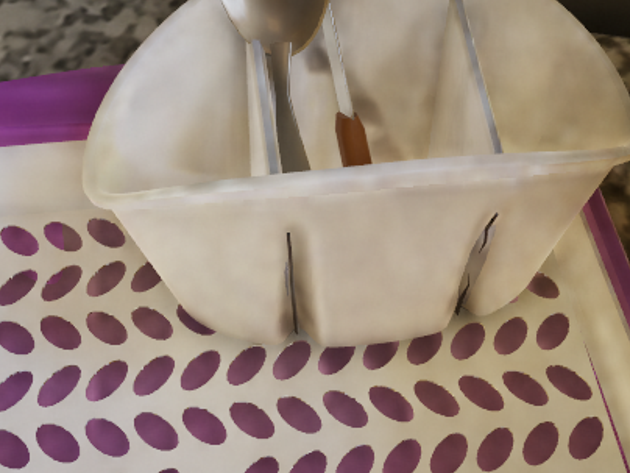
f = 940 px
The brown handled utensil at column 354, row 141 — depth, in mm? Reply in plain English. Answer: Estimated at 335 mm.
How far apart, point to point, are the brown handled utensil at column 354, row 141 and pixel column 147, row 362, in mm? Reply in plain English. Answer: The distance is about 112 mm.
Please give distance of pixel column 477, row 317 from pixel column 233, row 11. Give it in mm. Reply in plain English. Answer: Around 146 mm.
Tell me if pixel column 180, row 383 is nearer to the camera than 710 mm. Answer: yes
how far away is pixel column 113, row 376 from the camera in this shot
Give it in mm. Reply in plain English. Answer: Depth: 353 mm.
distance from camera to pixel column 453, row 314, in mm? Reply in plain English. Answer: It's roughly 365 mm from the lens.
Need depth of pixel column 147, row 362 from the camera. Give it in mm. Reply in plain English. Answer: I'd say 352 mm.
